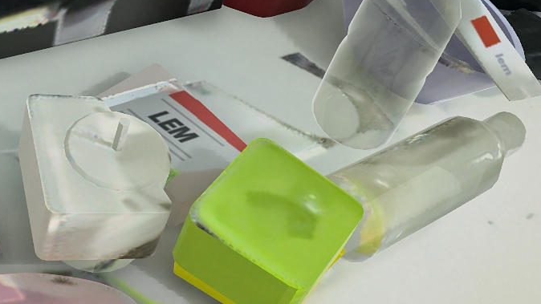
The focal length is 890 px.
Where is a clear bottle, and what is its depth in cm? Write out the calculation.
Position in the image: (353, 87)
Edge pixels: (348, 30), (427, 74)
Size in the image = √((427 - 348)² + (74 - 30)²) = 90 px
Physical size ≈ 4.1 cm
Distance from the camera = focal length × physical size / size in the image = 890 × 4.1 / 90 = 40.5 cm
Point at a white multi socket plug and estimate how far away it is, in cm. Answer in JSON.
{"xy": [115, 223], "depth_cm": 31.1}
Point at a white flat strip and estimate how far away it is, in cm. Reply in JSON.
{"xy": [495, 63], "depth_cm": 42.7}
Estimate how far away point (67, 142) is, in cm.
32.1
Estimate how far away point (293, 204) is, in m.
0.34
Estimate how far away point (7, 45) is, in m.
0.41
